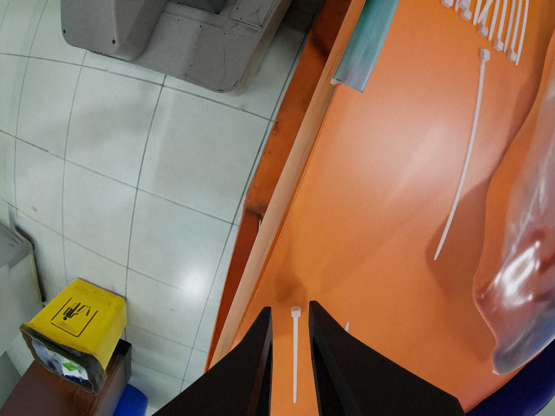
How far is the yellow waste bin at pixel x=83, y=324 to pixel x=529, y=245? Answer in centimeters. 131.6 centimeters
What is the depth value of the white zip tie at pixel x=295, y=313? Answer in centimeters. 11.2 centimeters
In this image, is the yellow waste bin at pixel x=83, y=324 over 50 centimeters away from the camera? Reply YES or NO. YES
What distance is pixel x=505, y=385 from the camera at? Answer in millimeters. 179 millimeters
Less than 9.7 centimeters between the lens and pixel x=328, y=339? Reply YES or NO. YES
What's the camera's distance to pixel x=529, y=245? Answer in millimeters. 71 millimeters
